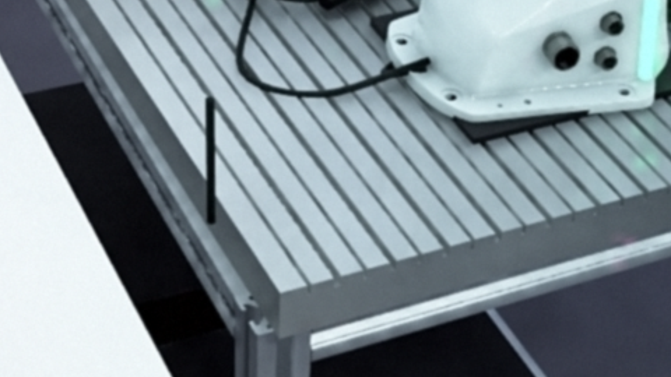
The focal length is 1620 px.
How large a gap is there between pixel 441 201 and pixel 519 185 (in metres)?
0.061

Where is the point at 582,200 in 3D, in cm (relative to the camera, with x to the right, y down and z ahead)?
(17.1, 0.8, 111.9)

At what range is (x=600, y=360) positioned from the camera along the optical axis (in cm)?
211.6

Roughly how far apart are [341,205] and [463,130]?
12.6 centimetres

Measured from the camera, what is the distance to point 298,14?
50.87 inches

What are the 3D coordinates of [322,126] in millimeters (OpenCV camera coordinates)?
(-9, -45, 1176)

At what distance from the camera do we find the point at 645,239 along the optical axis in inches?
46.07

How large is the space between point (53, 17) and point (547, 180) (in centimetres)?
47.9

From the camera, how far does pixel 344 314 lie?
1.067 meters

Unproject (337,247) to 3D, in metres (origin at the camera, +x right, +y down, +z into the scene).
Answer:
(0.001, 0.039, 1.067)

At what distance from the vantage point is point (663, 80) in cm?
123.1

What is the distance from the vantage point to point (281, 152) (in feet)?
3.767

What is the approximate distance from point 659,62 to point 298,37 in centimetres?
27.9

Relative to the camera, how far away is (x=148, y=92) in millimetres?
1197

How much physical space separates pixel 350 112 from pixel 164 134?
135 mm

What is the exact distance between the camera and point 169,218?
118.9cm

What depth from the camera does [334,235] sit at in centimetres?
107.7
